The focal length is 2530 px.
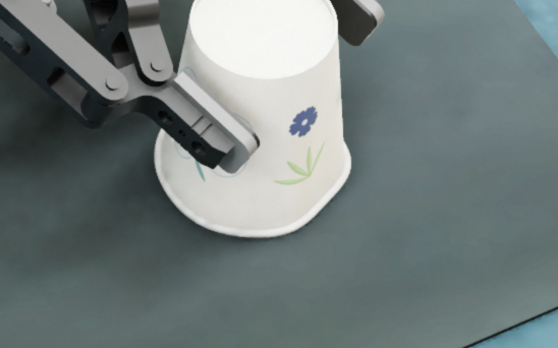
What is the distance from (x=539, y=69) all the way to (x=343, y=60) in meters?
0.078

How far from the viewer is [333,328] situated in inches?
36.46

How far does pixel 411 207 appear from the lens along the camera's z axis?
0.963 meters

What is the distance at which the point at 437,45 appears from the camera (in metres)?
1.014

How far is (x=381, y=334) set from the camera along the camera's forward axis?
0.926m

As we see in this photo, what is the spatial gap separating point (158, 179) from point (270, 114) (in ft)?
0.250

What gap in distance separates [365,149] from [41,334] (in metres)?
0.151

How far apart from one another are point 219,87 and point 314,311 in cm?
9.4

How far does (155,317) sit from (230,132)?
0.082m

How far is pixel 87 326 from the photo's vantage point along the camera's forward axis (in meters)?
0.919

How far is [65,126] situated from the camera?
3.195 feet

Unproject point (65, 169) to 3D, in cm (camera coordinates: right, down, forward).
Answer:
(-8.1, -0.2, 96.1)

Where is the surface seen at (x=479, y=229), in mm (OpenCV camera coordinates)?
(76, 21, 959)

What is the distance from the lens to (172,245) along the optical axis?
94.3cm

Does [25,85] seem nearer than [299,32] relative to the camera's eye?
No

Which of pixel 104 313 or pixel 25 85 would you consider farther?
pixel 25 85

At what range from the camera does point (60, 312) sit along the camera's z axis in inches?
36.27

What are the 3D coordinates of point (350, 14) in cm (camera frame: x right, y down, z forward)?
(2.6, -5.9, 93.2)

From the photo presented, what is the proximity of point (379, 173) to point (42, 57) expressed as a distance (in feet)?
0.517

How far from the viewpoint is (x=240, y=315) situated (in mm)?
926
